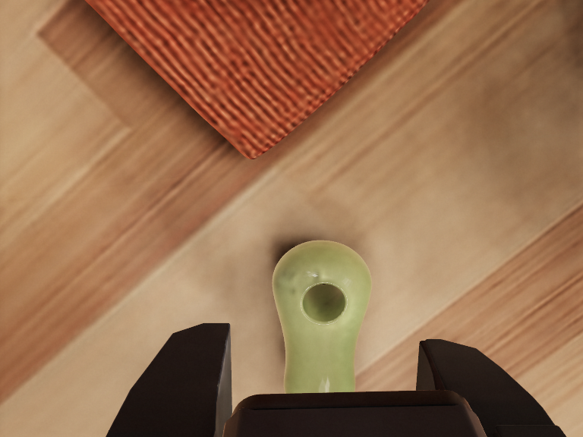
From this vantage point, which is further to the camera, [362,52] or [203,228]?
[203,228]

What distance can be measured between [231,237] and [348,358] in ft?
0.14

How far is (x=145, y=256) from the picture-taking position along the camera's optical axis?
162mm

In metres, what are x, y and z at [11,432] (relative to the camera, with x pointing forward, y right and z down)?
(0.178, -0.080, 0.061)

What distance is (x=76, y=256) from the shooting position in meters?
0.16

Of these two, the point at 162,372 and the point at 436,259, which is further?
the point at 436,259

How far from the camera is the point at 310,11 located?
134 millimetres

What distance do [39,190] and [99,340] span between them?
0.142ft

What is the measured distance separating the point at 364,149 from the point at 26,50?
0.273 ft

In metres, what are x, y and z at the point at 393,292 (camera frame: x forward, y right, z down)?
(0.166, 0.027, 0.020)

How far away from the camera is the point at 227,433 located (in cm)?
6.7

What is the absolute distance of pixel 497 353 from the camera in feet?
0.56

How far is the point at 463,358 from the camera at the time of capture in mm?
127

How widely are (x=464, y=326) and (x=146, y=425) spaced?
0.317 ft

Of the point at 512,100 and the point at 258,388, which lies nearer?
the point at 512,100

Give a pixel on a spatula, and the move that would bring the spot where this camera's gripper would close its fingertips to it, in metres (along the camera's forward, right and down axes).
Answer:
(325, 338), offset (0.007, 0.001, -0.008)

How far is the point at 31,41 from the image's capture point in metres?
0.15

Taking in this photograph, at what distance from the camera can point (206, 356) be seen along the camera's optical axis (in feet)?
0.41
